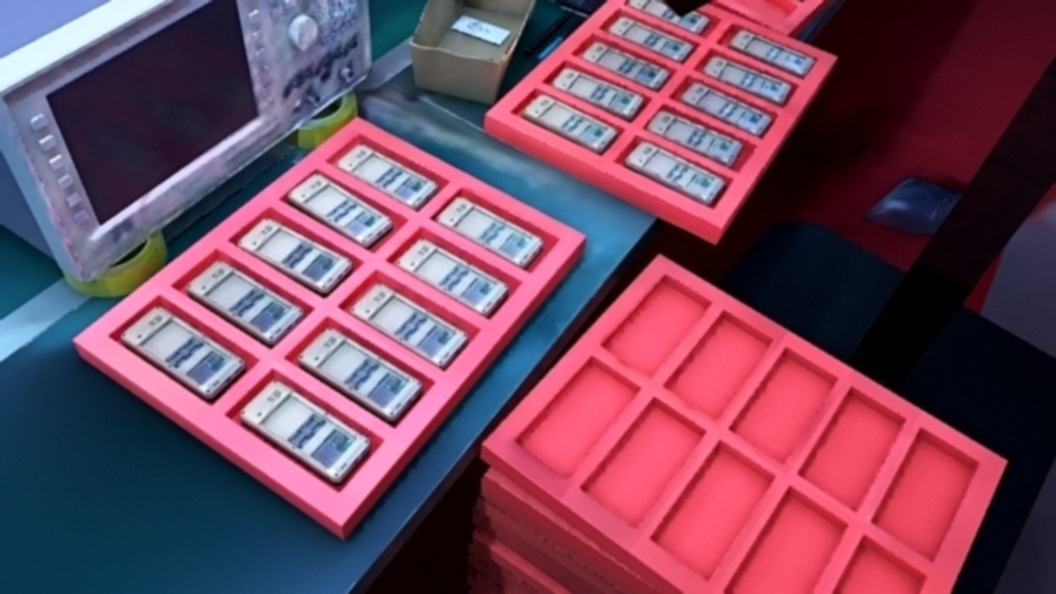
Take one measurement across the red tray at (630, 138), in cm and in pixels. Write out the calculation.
Real size ≈ 31.7 cm
Opposite edges: (560, 45), (777, 151)
Size in the image = sqrt((777 - 560)^2 + (151 - 45)^2) = 242 px
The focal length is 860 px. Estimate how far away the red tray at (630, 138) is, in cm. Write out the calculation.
Depth = focal length * real size / size in the image = 860 * 31.7 / 242 = 112.7 cm
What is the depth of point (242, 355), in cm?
81.3
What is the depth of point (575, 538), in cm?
78.6
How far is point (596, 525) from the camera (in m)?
0.759
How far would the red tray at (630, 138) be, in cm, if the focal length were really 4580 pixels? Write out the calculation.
Depth = focal length * real size / size in the image = 4580 * 31.7 / 242 = 599.9 cm
